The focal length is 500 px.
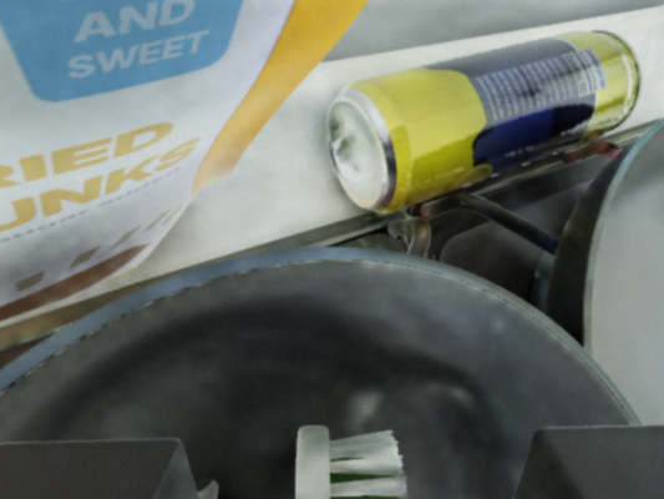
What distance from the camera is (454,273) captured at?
0.099 metres

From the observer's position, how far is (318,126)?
226 millimetres

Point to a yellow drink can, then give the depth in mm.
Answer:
(481, 126), 197 mm

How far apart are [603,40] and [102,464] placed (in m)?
0.266

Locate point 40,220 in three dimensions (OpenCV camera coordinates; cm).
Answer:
(-4.3, -0.4, 7.5)

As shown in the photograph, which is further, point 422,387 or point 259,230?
point 259,230

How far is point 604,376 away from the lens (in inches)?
4.24

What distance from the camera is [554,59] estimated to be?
216 millimetres

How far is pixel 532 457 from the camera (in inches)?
1.88

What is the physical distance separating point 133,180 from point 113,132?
2.3 centimetres

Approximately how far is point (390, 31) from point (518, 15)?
11.2 cm

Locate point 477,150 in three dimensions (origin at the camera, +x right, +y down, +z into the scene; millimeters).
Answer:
(59, -40, 200)

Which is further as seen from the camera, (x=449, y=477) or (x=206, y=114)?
(x=449, y=477)

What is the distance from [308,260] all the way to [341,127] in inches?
5.44

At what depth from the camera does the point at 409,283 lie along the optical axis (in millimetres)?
108

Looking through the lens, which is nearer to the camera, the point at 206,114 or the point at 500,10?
the point at 206,114

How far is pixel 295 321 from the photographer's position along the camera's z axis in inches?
6.40

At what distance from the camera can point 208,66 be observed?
2.10 inches
